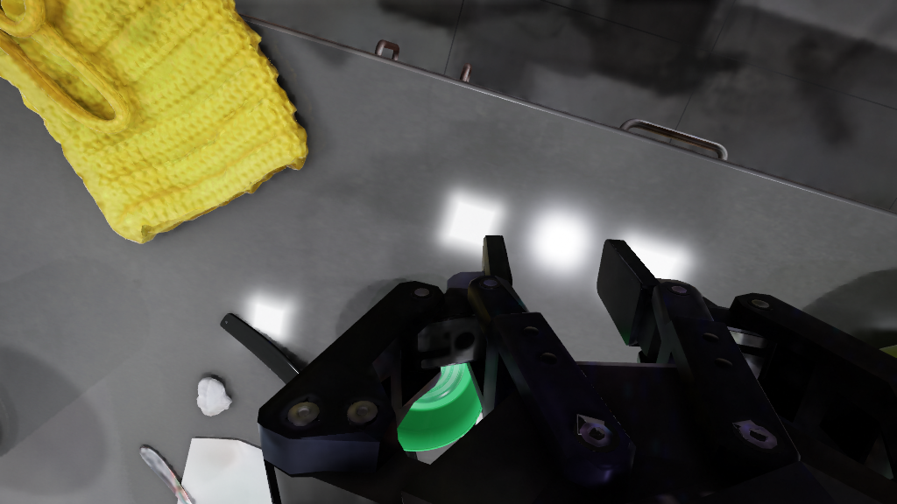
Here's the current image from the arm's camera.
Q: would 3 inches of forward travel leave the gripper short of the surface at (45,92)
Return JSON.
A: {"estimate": true}
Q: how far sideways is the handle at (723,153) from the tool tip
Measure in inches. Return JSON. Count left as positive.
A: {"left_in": -8.0}
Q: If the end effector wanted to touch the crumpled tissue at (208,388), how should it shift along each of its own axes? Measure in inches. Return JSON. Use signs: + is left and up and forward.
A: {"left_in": 10.3, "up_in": -8.3, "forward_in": 6.7}
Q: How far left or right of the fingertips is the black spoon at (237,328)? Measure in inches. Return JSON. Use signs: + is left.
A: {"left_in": 9.0}
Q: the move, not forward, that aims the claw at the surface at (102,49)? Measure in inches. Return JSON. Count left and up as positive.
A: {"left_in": 10.7, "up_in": 2.8}
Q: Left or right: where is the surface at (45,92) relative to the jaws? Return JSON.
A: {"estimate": "left"}
